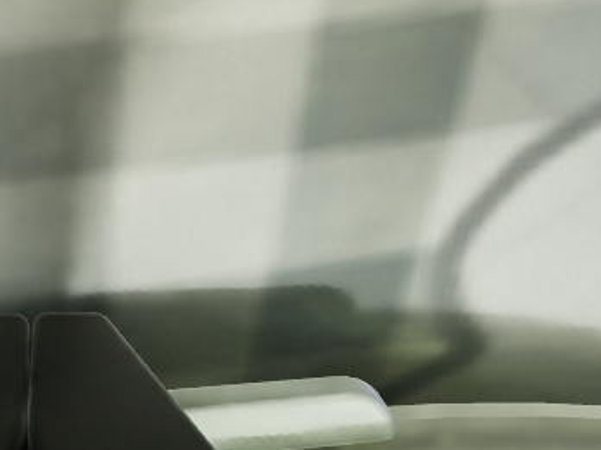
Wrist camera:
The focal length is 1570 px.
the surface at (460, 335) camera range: 11.2 cm
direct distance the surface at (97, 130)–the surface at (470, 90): 2.2 cm
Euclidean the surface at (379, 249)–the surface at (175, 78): 2.2 cm
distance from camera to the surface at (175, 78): 8.7 cm
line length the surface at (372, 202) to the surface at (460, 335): 1.7 cm
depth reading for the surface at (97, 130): 8.8 cm
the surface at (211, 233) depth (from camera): 9.6 cm
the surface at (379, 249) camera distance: 10.2 cm
